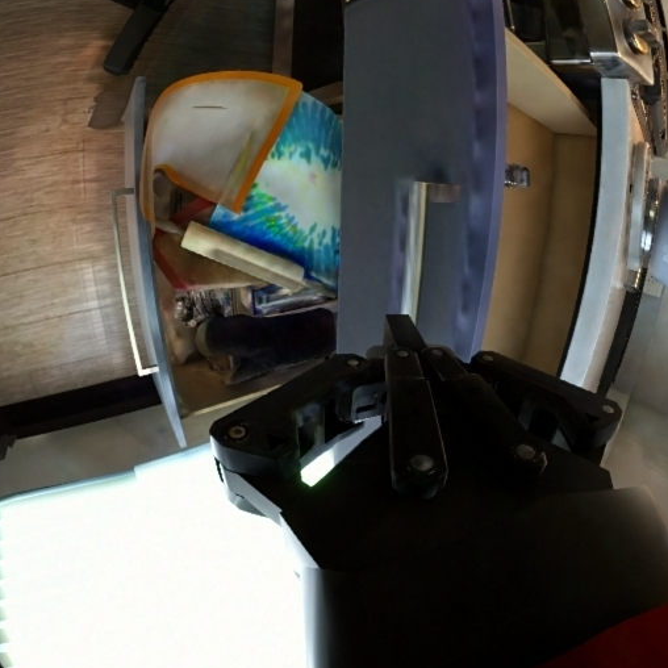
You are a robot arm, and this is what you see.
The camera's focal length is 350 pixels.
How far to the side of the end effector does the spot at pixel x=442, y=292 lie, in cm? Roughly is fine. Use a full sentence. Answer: With respect to the gripper tips, the lateral displacement of the spot at pixel x=442, y=292 is 5 cm to the right.
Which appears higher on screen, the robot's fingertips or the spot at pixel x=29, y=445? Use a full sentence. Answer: The robot's fingertips are higher in the 2D image.
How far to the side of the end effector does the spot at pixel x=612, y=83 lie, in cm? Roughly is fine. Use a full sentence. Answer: The side-to-side move that centers the gripper on the spot at pixel x=612, y=83 is 32 cm to the right.
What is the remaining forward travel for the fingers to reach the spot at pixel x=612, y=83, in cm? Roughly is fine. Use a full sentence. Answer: Along the gripper's pointing direction, the spot at pixel x=612, y=83 lies ahead of the fingertips by 19 cm.
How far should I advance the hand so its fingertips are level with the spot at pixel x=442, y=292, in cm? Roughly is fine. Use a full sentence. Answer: Moving straight along its axis, the tool tip reaches the level of the spot at pixel x=442, y=292 after 7 cm.
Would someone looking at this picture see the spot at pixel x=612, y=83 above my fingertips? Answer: Yes.
